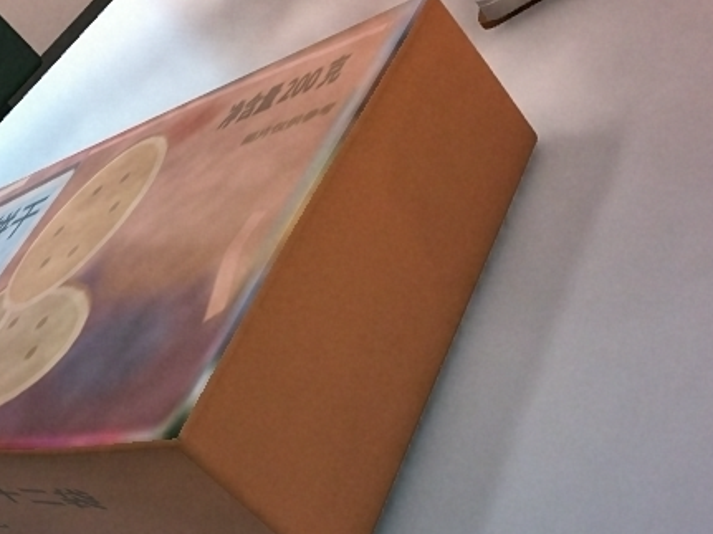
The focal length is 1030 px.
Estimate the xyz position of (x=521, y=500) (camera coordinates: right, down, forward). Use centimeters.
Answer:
(2.2, 3.1, 14.1)

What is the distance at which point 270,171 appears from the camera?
0.172 m

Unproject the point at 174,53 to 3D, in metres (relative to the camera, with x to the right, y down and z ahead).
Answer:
(-0.080, -0.094, 0.445)

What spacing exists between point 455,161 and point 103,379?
7.1 centimetres

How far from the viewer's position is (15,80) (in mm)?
1749

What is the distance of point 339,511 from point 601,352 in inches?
1.72

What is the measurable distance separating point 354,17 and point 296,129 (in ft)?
0.516

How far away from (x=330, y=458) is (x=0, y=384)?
0.069 m

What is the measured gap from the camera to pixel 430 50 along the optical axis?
180 millimetres

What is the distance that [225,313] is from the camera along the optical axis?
0.145m

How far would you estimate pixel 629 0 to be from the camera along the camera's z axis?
8.66 inches

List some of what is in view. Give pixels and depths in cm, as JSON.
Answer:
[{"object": "orange food box", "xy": [328, 195], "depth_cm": 15.7}]

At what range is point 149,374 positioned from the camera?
0.147 m

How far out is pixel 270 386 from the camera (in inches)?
5.61

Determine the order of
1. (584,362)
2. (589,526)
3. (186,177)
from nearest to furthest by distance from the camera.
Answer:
1. (589,526)
2. (584,362)
3. (186,177)

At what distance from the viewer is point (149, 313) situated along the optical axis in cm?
16.2

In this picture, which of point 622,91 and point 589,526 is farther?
point 622,91

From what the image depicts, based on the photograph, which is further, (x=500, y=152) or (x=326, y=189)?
(x=500, y=152)
